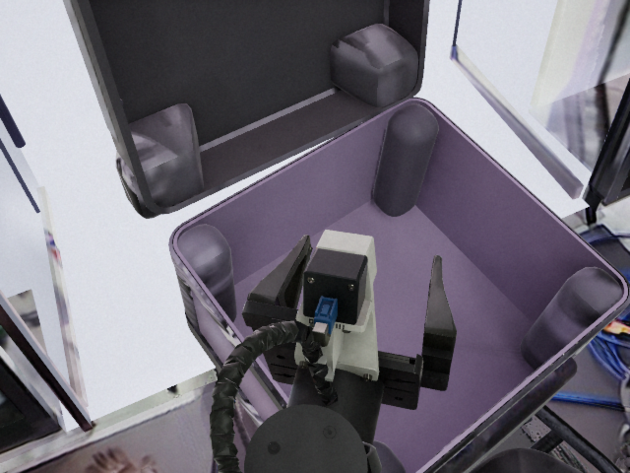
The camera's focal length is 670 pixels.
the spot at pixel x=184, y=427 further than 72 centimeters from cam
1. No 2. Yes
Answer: 2.
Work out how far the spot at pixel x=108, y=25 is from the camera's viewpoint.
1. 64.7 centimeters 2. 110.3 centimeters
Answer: 1.
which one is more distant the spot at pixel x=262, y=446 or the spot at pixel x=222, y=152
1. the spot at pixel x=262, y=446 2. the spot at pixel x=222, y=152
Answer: 2.
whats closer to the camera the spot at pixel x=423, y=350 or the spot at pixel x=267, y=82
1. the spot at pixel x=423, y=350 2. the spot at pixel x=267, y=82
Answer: 1.
